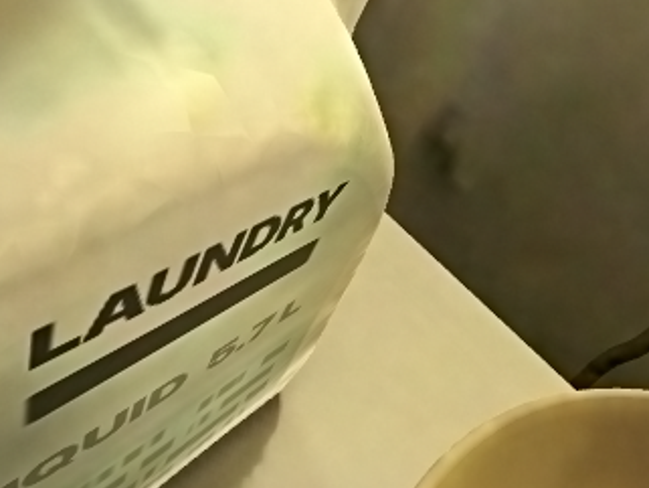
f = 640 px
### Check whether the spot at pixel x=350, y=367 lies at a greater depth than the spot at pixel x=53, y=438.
yep

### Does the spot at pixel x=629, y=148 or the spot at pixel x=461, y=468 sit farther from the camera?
the spot at pixel x=629, y=148

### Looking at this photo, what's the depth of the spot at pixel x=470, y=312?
16.2 inches

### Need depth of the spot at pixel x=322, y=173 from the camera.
6.0 inches

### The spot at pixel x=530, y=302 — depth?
28.3 inches

